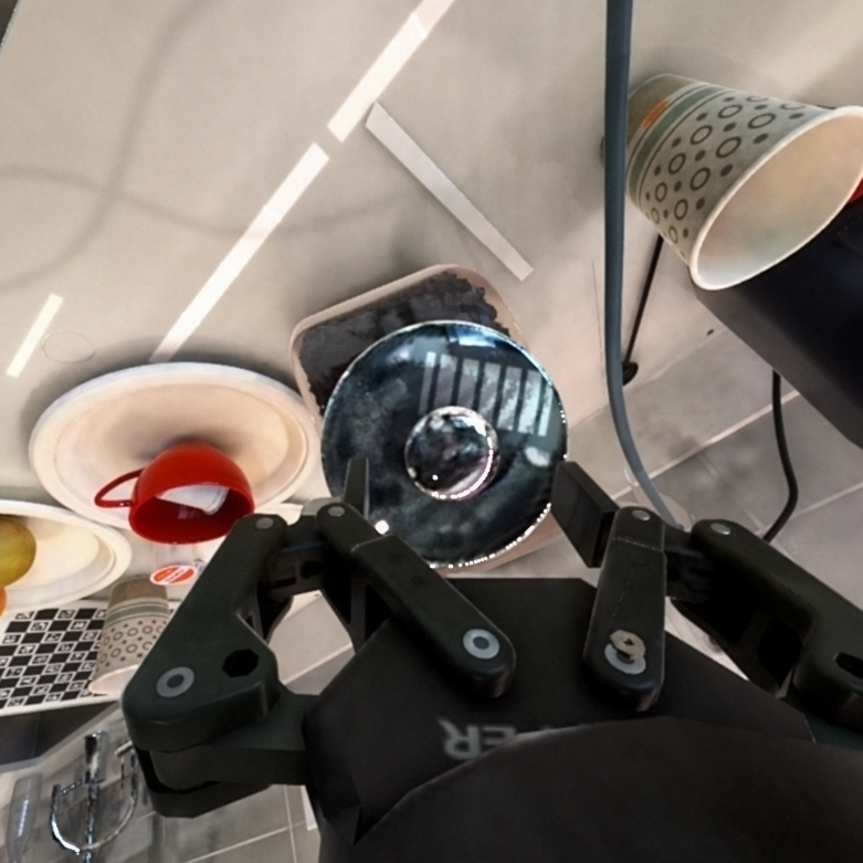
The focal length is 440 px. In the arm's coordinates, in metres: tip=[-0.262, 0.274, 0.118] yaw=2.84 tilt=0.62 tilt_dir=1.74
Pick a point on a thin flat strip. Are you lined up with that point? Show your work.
Thin flat strip: at (496, 241)
Where the gripper would land if it went straight down: (399, 353)
Offset right in the picture ~ 0.113 m
Offset up in the picture ~ -0.020 m (as if seen from straight overhead; perspective puts the point's pixel above the landing spot)
Picture right, in the arm's axes = (cos(yaw), sin(yaw)) = (cos(2.84), sin(2.84)) = (-0.955, 0.297)
Picture up, in the arm's axes = (-sin(yaw), cos(yaw)) = (-0.297, -0.955)
Move = offset right * picture right + offset up * picture up = 0.113 * (-0.955, 0.297) + (-0.020) * (-0.297, -0.955) = (-0.102, 0.053) m
Goal = tip + move = (-0.262, 0.274) + (-0.102, 0.053) = (-0.364, 0.327) m
Length of the move = sqrt((-0.102)**2 + 0.053**2) = 0.115 m
Lined up (within 0.02 m)? 0.115 >= 0.02, so no
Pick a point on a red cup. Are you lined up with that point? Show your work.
Red cup: at (158, 477)
Where the gripper would land if it went straight down: (399, 353)
Offset right in the picture ~ -0.163 m
Offset up in the picture ~ -0.133 m
Picture right, in the arm's axes = (cos(yaw), sin(yaw)) = (cos(2.84), sin(2.84)) = (-0.955, 0.297)
Picture up, in the arm's axes = (-sin(yaw), cos(yaw)) = (-0.297, -0.955)
Move = offset right * picture right + offset up * picture up = -0.163 * (-0.955, 0.297) + (-0.133) * (-0.297, -0.955) = (0.195, 0.079) m
Goal = tip + move = (-0.262, 0.274) + (0.195, 0.079) = (-0.067, 0.353) m
Length of the move = sqrt(0.195**2 + 0.079**2) = 0.210 m
Lined up (within 0.02 m)? 0.210 >= 0.02, so no
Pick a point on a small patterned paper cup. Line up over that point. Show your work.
Small patterned paper cup: at (684, 166)
Where the gripper would land if it went straight down: (399, 353)
Offset right in the picture ~ 0.168 m
Offset up in the picture ~ 0.051 m
Picture right, in the arm's axes = (cos(yaw), sin(yaw)) = (cos(2.84), sin(2.84)) = (-0.955, 0.297)
Picture up, in the arm's axes = (-sin(yaw), cos(yaw)) = (-0.297, -0.955)
Move = offset right * picture right + offset up * picture up = 0.168 * (-0.955, 0.297) + 0.051 * (-0.297, -0.955) = (-0.176, 0.001) m
Goal = tip + move = (-0.262, 0.274) + (-0.176, 0.001) = (-0.438, 0.275) m
Length of the move = sqrt((-0.176)**2 + 0.001**2) = 0.176 m
Lined up before moving (within 0.02 m)? 0.176 >= 0.02, so no
